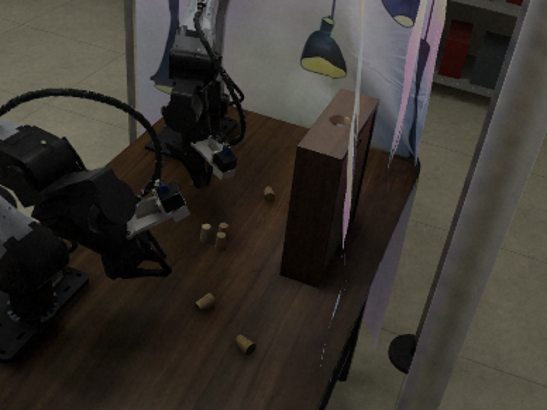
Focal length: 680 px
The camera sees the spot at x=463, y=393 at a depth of 194.9 cm.
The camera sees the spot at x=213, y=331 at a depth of 108.5 cm.
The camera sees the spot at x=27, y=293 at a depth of 101.0 cm.
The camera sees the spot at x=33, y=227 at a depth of 99.4 cm.
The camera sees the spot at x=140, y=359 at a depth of 103.0 cm.
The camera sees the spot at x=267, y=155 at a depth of 150.2 cm.
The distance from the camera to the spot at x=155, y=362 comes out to 102.8 cm.
